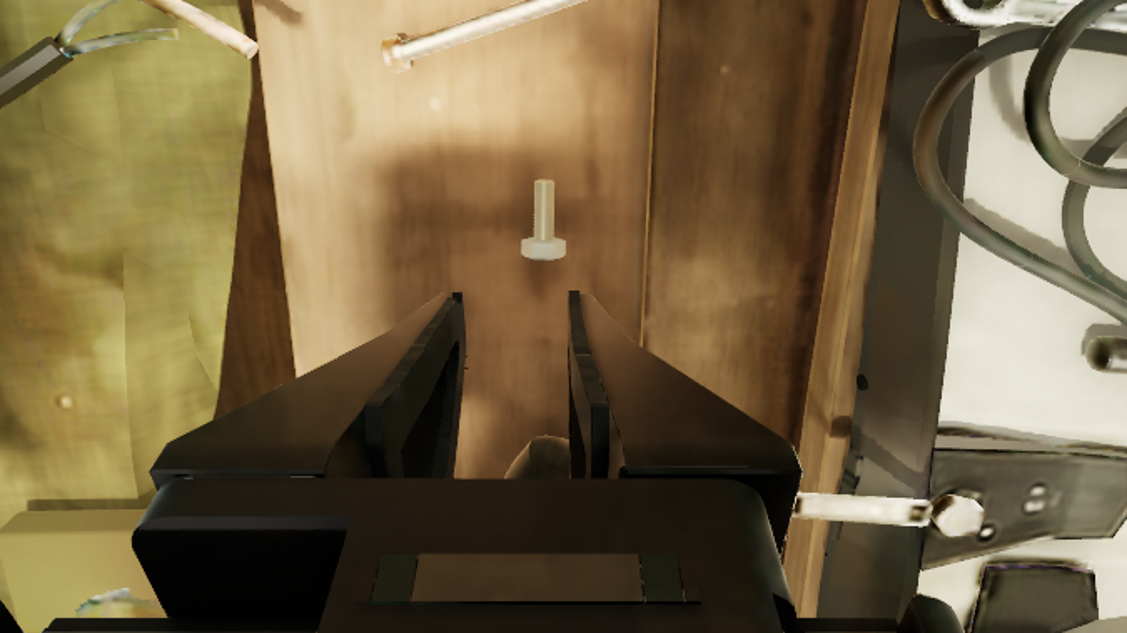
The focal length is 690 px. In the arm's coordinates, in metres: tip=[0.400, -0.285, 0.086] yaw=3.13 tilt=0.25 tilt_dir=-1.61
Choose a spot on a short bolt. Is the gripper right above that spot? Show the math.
Short bolt: pixel (541, 251)
Going straight down, the gripper lands at: (521, 279)
Offset right in the image ≈ 0.006 m
Offset up in the image ≈ 0.010 m
Image right, in the arm's axes = (cos(yaw), sin(yaw)) = (cos(3.13), sin(3.13)) = (-1.000, 0.012)
Image up, in the arm's axes = (-sin(yaw), cos(yaw)) = (-0.012, -1.000)
Move = offset right × image right + offset up × image up = 0.006 × (-1.000, 0.012) + 0.010 × (-0.012, -1.000) = (-0.006, -0.010) m
Target = tip + move = (0.400, -0.285) + (-0.006, -0.010) = (0.394, -0.295) m
Length of the move = √((-0.006)² + (-0.010)²) = 0.012 m
Lined up (within 0.02 m)? 0.012 < 0.02, so yes
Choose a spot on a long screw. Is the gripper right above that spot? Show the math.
Long screw: pixel (426, 42)
Going straight down, the gripper lands at: (521, 279)
Offset right in the image ≈ -0.020 m
Offset up in the image ≈ 0.060 m
Image right, in the arm's axes = (cos(yaw), sin(yaw)) = (cos(3.13), sin(3.13)) = (-1.000, 0.012)
Image up, in the arm's axes = (-sin(yaw), cos(yaw)) = (-0.012, -1.000)
Move = offset right × image right + offset up × image up = -0.020 × (-1.000, 0.012) + 0.060 × (-0.012, -1.000) = (0.019, -0.060) m
Target = tip + move = (0.400, -0.285) + (0.019, -0.060) = (0.419, -0.345) m
Length of the move = √(0.019² + (-0.060)²) = 0.063 m
Lined up (within 0.02 m)? 0.063 ≥ 0.02, so no
